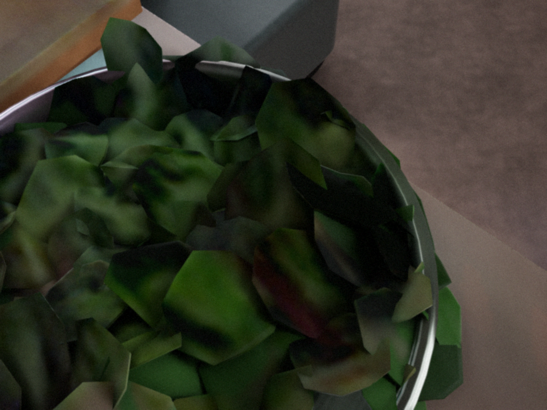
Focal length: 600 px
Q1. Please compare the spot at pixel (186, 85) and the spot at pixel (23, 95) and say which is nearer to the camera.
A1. the spot at pixel (186, 85)

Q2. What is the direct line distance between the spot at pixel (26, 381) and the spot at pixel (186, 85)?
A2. roughly 5.1 inches

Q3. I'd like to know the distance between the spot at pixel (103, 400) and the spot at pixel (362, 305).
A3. roughly 3.0 inches

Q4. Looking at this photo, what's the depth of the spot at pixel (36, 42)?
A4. roughly 11.1 inches

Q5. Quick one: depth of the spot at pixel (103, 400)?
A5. roughly 5.5 inches

